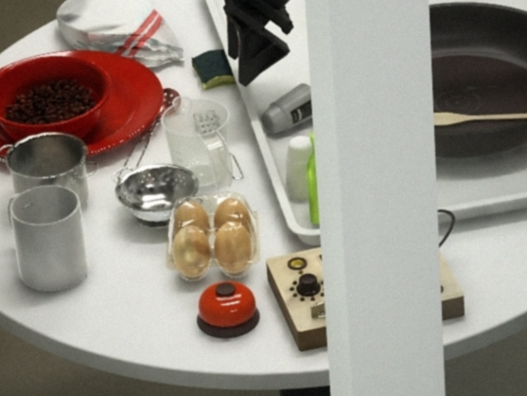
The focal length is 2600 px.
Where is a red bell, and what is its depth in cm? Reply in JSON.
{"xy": [224, 303], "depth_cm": 291.6}
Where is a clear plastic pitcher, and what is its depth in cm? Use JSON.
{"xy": [191, 150], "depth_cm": 313.2}
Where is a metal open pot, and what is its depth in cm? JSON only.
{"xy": [65, 158], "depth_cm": 318.8}
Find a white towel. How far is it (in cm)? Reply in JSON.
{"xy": [136, 28], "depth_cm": 341.8}
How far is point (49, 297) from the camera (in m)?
3.008
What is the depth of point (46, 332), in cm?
295.4
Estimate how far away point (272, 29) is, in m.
3.472
